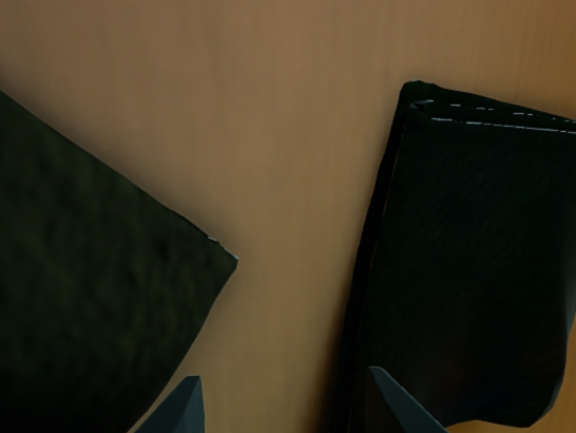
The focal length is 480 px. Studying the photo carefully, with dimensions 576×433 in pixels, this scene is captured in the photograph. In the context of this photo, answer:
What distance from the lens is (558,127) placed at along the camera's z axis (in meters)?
0.190

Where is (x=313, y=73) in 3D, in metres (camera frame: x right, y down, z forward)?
(0.007, -0.039, 0.130)

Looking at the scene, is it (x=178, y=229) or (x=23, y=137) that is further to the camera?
(x=178, y=229)

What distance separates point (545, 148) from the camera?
0.186 m

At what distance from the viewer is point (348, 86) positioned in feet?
0.451

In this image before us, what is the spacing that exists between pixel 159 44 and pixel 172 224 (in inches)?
1.57

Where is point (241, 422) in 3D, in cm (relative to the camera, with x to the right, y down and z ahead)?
(-1.5, 6.7, 16.4)

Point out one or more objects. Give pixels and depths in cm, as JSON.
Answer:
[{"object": "folded black towel", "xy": [435, 289], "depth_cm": 17.6}]

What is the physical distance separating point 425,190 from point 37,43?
116 mm

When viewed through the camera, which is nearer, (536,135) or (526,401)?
(536,135)

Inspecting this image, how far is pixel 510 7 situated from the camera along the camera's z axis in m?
0.162

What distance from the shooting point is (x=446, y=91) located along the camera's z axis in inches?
6.18

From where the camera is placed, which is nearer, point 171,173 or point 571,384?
point 171,173

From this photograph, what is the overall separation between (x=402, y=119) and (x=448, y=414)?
137 mm

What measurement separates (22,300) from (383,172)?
0.108 meters

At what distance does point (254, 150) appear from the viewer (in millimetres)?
129

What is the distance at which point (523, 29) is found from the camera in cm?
17.0

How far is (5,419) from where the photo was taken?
0.093 metres
